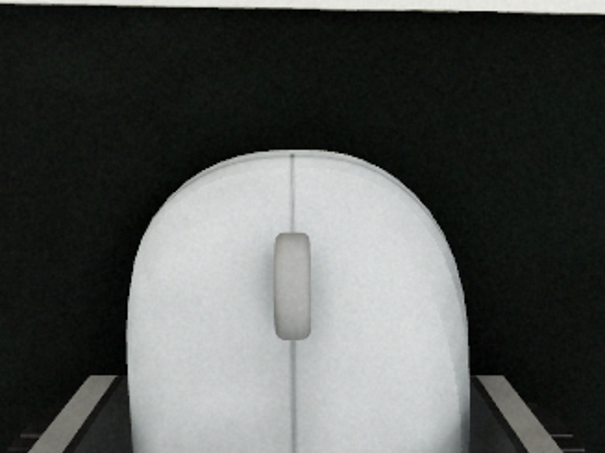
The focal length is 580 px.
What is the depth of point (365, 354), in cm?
9.5
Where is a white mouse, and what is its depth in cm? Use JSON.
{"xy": [296, 400], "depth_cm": 9.3}
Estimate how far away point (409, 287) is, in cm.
9.8
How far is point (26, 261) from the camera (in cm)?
12.0
